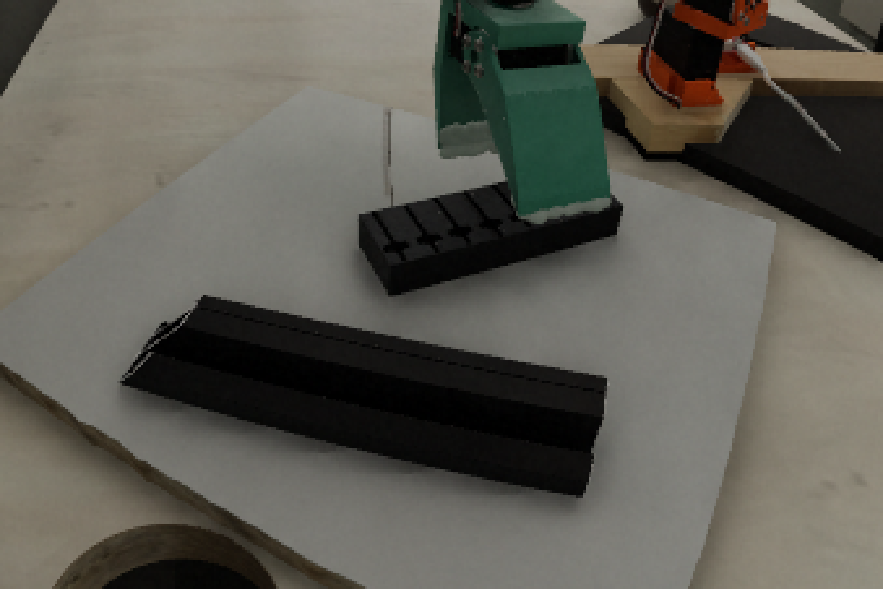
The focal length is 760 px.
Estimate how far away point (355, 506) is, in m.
0.23
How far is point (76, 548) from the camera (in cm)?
23.3
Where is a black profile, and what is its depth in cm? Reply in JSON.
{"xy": [363, 410], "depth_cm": 24.5}
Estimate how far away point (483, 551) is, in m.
0.22
